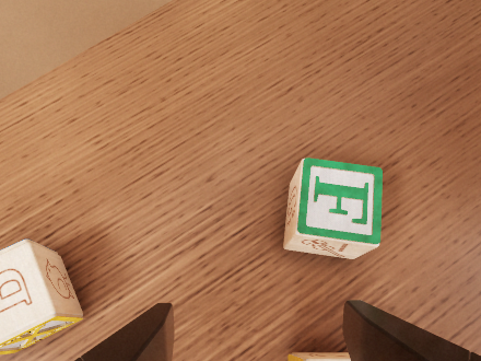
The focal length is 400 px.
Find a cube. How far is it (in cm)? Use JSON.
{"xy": [350, 226], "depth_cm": 13.9}
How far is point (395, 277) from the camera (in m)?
0.16
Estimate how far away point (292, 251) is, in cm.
16.7
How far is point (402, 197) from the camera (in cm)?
17.4
